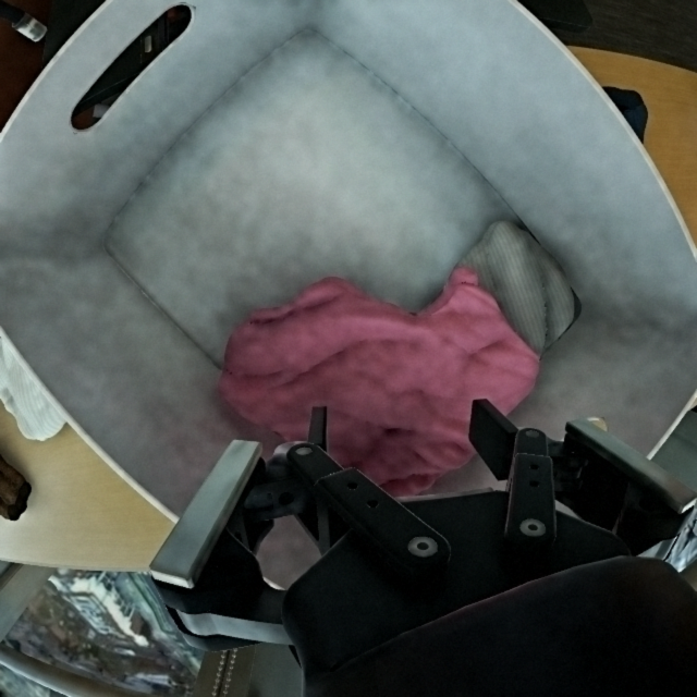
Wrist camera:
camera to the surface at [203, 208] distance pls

26.2 centimeters

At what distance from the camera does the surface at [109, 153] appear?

18.9 centimeters

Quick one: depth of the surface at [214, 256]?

27.0 centimeters

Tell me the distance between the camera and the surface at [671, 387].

16.1 centimeters

